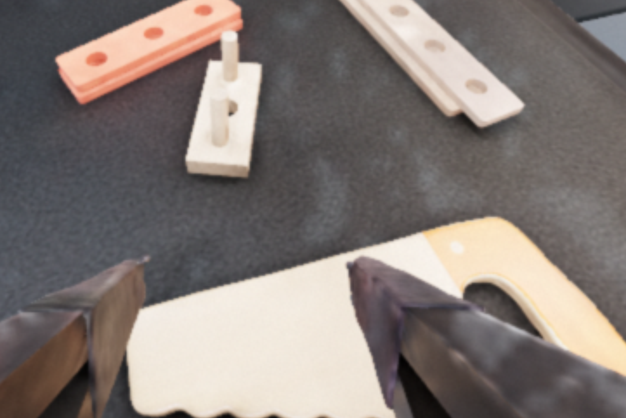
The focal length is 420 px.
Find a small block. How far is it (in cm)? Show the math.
Position in the image: (233, 151)
Opposite edges: (216, 174), (235, 31)
Size in pixels = sqrt((235 - 216)^2 + (174 - 31)^2) = 144 px
Physical size: about 7.0 cm
Depth = focal length * physical size / size in pixels = 420 * 7.0 / 144 = 20.4 cm
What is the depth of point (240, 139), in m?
0.200
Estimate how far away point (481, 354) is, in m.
0.054
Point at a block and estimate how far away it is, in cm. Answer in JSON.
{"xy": [186, 51], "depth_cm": 24.7}
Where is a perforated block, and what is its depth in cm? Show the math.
Position in the image: (129, 40)
Opposite edges: (66, 76), (230, 1)
Size in pixels = sqrt((230 - 66)^2 + (76 - 1)^2) = 180 px
Physical size: about 10.8 cm
Depth = focal length * physical size / size in pixels = 420 * 10.8 / 180 = 25.2 cm
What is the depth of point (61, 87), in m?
0.234
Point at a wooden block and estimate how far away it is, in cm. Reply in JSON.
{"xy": [486, 111], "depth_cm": 21.1}
